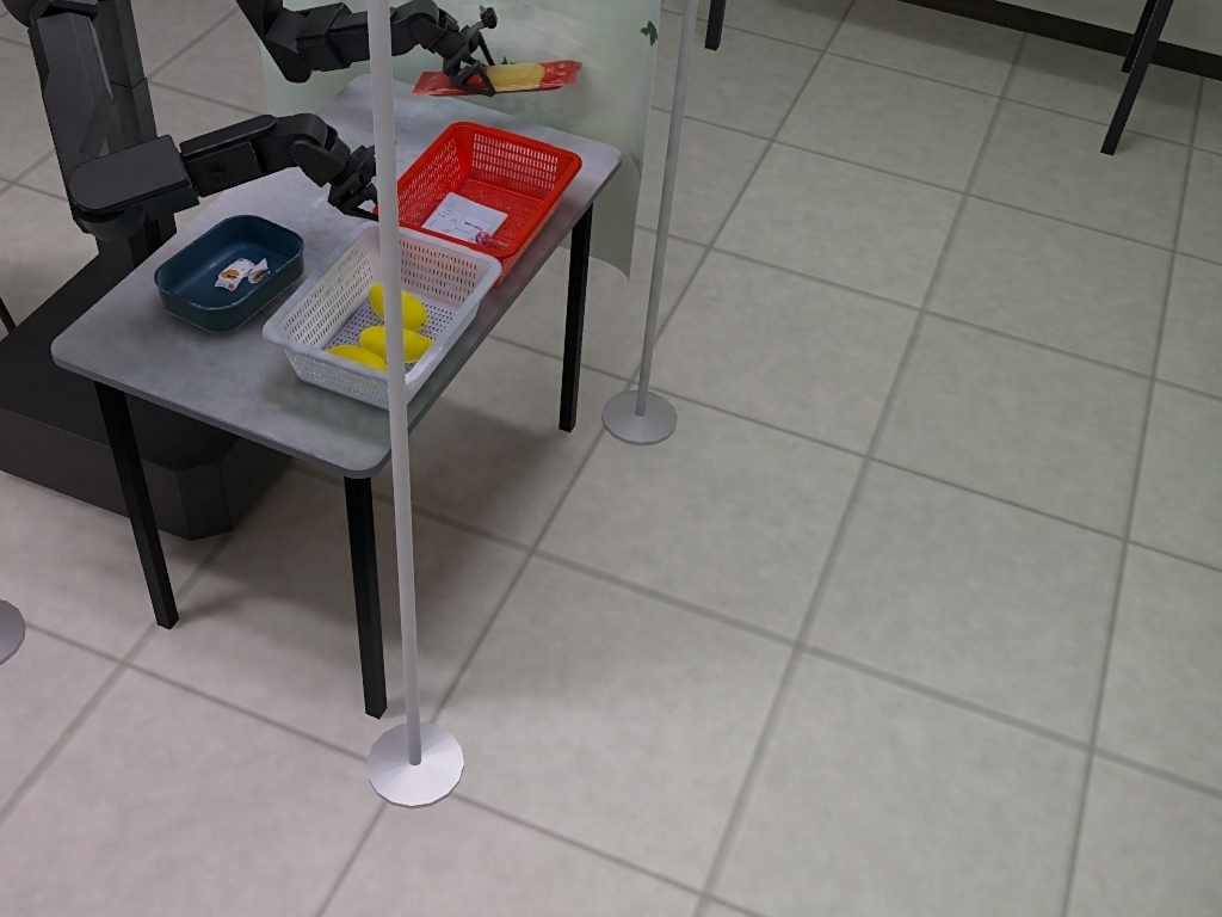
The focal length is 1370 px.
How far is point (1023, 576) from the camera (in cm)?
300.4
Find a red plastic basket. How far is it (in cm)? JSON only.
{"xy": [538, 220], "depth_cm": 236.3}
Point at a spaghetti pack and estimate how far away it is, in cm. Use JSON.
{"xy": [529, 80], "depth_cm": 259.9}
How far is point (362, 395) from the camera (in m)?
2.151
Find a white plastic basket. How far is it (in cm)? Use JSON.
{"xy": [316, 351], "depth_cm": 208.3}
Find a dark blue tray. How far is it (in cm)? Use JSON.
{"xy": [258, 238], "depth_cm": 240.6}
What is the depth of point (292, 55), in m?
2.636
